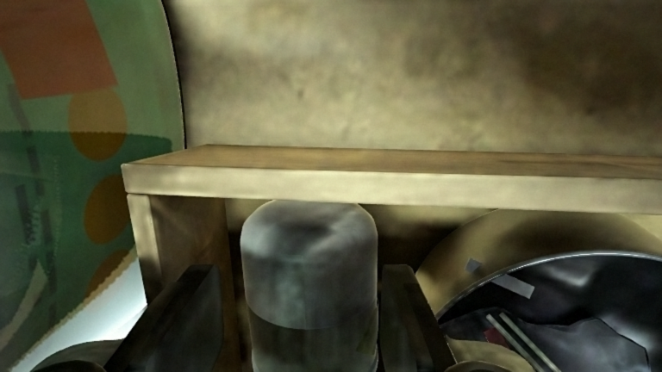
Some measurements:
### In the actual world, pixel <37, 255> is how far from pixel <265, 341>?
about 0.054 metres

### What distance is pixel <265, 341> from the camera at?
about 0.100 metres

### Tell me how far into the scene pixel <153, 96> sits, measured from the camera.
about 0.107 metres

### What's the range from the camera to pixel <353, 266>?
about 0.094 metres

### Pixel <87, 113> and pixel <522, 124>: distance?
about 0.111 metres

